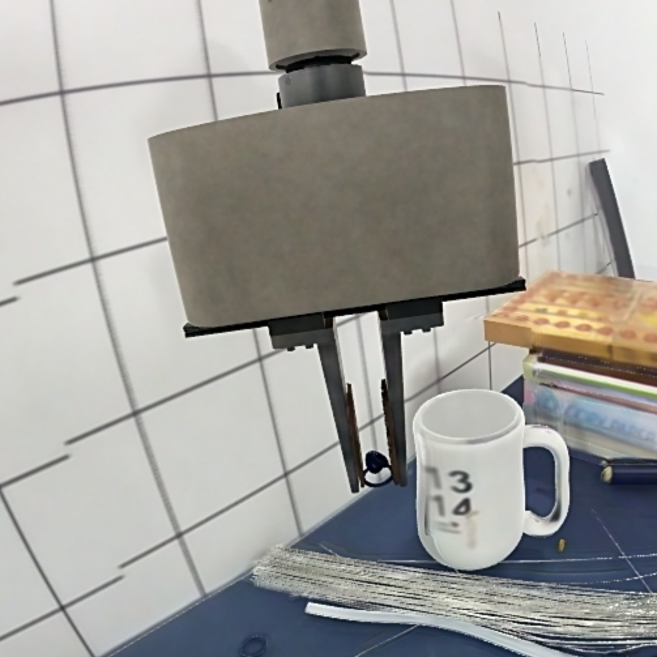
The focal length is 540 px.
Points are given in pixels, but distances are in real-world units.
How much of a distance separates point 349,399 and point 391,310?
0.05 m

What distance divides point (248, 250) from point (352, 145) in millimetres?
57

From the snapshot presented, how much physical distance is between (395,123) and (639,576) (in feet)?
1.11

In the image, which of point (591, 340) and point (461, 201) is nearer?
point (461, 201)

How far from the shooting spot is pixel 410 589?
34.7cm

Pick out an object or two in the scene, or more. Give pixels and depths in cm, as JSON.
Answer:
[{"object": "white mug", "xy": [472, 524], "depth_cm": 33.4}]

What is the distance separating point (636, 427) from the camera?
16.35 inches

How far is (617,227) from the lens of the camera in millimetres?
803

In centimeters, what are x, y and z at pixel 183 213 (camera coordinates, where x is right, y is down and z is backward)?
(-5.8, -4.6, -20.6)

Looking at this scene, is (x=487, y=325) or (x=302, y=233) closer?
(x=302, y=233)

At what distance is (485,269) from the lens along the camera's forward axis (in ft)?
0.69

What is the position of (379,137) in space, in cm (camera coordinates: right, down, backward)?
(1.9, -7.2, -19.4)

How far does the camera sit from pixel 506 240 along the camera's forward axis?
0.21 m

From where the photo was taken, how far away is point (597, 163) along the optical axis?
76.6cm

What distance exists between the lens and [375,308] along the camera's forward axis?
0.23 meters

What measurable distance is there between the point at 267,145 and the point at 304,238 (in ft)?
0.13

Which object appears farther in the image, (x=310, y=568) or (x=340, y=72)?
(x=310, y=568)

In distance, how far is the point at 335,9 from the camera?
0.18m
